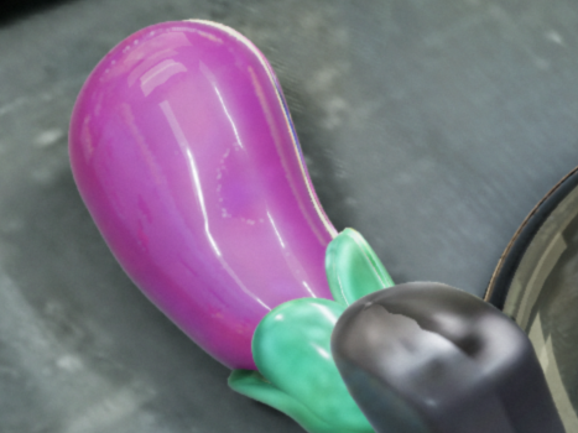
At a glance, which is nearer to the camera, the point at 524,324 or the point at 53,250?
the point at 524,324

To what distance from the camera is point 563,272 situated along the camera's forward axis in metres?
0.350

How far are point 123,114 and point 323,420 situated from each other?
0.056m

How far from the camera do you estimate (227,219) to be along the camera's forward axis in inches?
13.20

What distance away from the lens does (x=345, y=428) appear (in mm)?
330

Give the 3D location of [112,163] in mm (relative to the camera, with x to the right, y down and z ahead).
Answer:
(-27, -8, 341)

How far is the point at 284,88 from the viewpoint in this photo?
388 millimetres

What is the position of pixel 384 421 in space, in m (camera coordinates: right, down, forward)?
(0.008, 0.016, 0.180)

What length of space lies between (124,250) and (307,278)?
0.030 metres

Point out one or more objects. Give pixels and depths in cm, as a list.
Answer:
- purple vegetable [250,230]: 33.5 cm

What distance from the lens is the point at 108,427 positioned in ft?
1.147

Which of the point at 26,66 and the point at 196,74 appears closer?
the point at 196,74

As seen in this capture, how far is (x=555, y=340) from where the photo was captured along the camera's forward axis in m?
0.343

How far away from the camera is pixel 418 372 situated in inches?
6.85

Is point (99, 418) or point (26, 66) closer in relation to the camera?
point (99, 418)

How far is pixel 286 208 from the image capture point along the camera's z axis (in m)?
0.338

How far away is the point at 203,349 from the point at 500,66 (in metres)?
0.083
